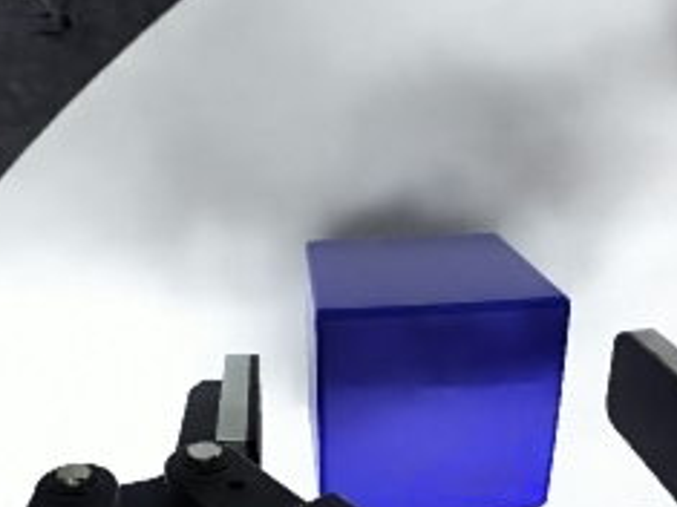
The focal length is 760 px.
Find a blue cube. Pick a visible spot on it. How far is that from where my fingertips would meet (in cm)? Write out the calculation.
Where the fingertips would meet: at (434, 366), depth ≈ 16.4 cm
Blue cube: at (465, 332), depth ≈ 13.7 cm
Forward = object depth - fingertip depth = 13.7 - 16.4 = -2.7 cm
Right of the fingertips ≈ 0.1 cm
Down from the fingertips ≈ -1.4 cm
Straight-line distance = √(forward² + right² + down²) = √((-2.7)² + 0.1² + (-1.4)²) = 3.0 cm
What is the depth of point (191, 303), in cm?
18.5
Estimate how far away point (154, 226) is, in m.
0.181
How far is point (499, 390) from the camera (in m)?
0.140
